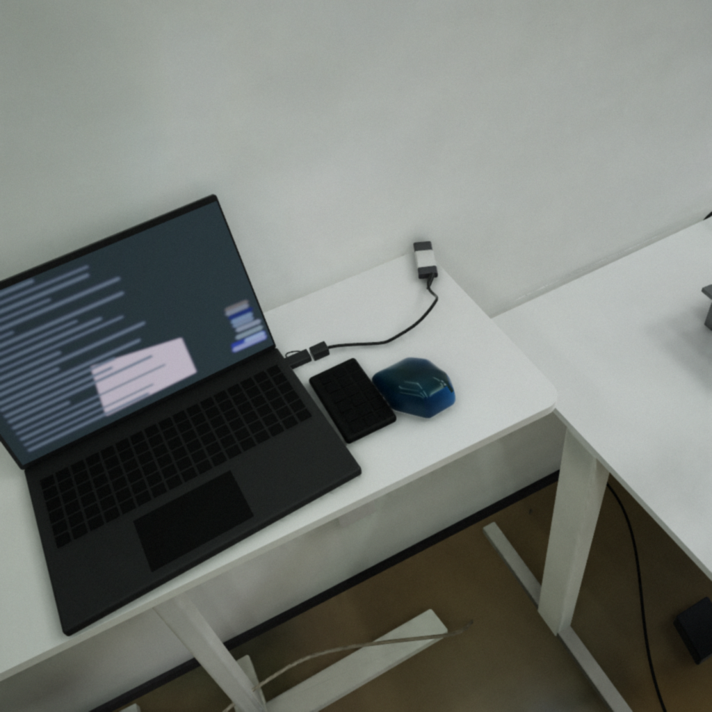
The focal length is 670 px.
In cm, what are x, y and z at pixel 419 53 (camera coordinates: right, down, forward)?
(8.0, -37.9, 84.5)

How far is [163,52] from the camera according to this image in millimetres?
716

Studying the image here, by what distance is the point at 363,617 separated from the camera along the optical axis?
161.8 centimetres

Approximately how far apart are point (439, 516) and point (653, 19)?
1.138m

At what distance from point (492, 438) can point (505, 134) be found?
46.6 cm

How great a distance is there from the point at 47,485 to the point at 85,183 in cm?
35.9

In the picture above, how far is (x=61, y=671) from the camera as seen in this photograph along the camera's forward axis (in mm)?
1374

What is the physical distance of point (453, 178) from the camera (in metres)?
0.997

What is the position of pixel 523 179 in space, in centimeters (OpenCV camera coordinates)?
(26.3, -27.7, 106.0)

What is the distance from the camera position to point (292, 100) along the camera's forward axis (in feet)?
2.664

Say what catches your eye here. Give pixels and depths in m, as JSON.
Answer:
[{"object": "usb adapter", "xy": [427, 268], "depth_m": 0.987}, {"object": "mouse", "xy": [420, 398], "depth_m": 0.798}, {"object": "laptop", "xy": [110, 357], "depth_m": 0.819}]

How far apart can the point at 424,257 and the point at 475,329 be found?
0.158 meters

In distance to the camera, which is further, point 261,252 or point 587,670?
point 587,670

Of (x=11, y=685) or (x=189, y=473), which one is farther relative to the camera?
(x=11, y=685)

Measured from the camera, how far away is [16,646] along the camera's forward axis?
27.21 inches

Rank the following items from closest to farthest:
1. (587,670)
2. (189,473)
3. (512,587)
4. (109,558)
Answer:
(109,558)
(189,473)
(587,670)
(512,587)

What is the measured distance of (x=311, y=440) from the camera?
2.630 ft

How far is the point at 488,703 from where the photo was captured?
1.456 meters
